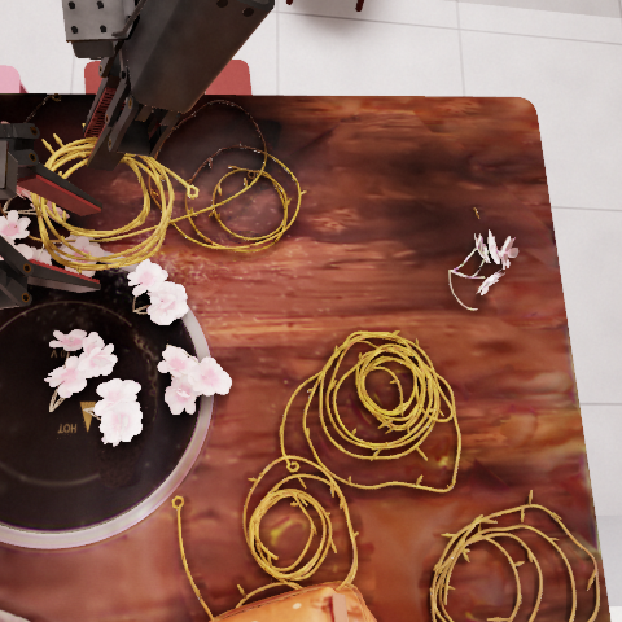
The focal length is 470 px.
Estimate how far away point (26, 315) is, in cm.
50.6
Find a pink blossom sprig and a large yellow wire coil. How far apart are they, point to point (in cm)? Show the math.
Pink blossom sprig: pixel (165, 301), depth ≈ 50.3 cm
Large yellow wire coil: pixel (368, 403), depth ≈ 52.0 cm
Difference in the image plane ≈ 25.0 cm
Depth difference = 52.0 - 50.3 = 1.7 cm
Distance = sqrt(difference in the image plane^2 + depth difference^2) = sqrt(25.0^2 + 1.7^2) = 25.1 cm
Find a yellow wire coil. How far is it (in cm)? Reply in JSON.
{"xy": [450, 563], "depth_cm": 50.1}
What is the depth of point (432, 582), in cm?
50.6
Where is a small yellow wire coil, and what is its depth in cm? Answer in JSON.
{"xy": [152, 241], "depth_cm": 40.5}
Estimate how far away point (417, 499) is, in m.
0.519
